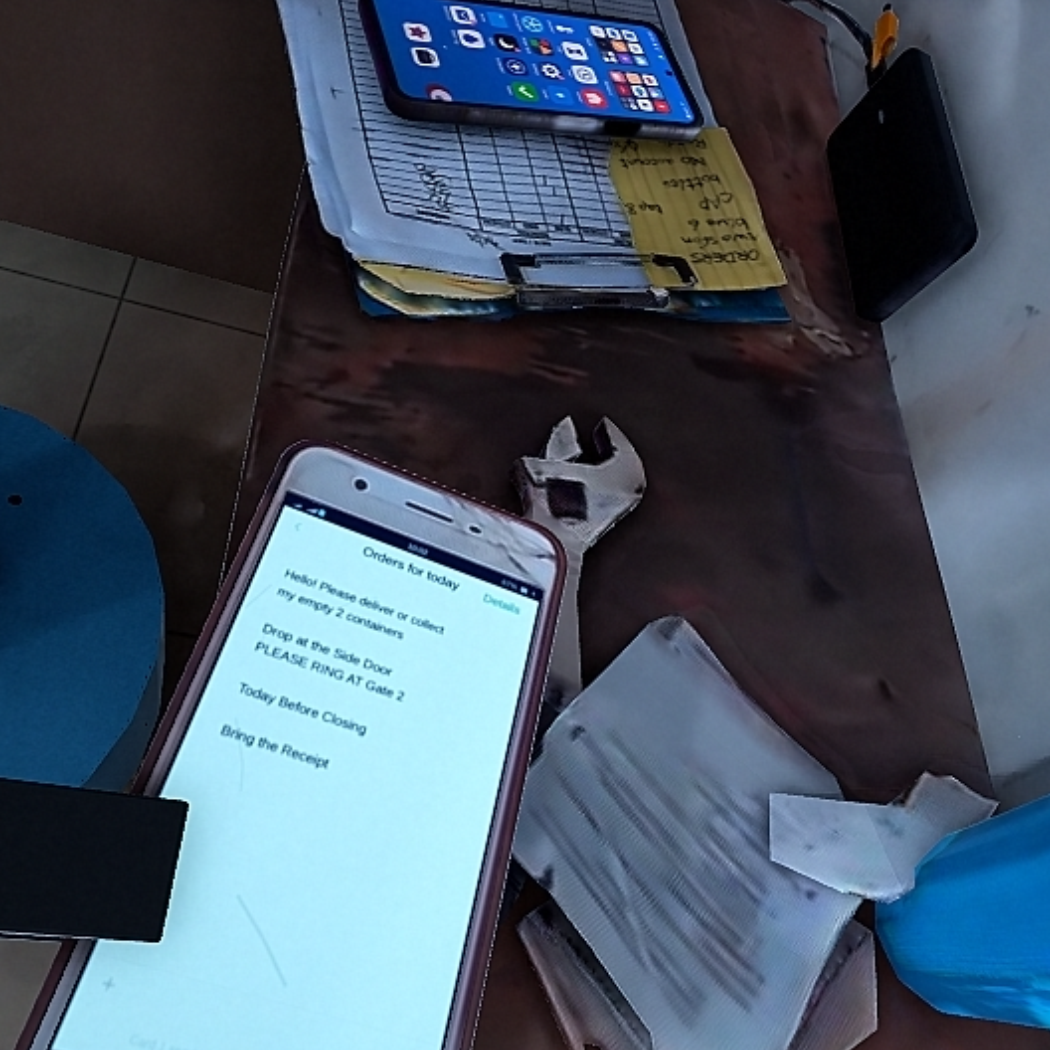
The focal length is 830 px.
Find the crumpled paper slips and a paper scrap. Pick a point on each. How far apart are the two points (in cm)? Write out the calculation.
Crumpled paper slips: at (691, 774), depth ~ 27.8 cm
Paper scrap: at (840, 838), depth ~ 27.1 cm
Difference across the image ~ 5.1 cm
Depth difference = 27.8 - 27.1 = 0.7 cm
Distance = sqrt(difference across the image**2 + depth difference**2) = sqrt(5.1**2 + 0.7**2) = 5.1 cm
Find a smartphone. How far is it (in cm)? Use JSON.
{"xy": [569, 70], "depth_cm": 40.3}
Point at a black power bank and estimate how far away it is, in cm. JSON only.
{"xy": [895, 219], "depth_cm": 41.1}
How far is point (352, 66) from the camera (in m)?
0.380
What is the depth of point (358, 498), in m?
0.201
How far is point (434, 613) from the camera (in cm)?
19.4
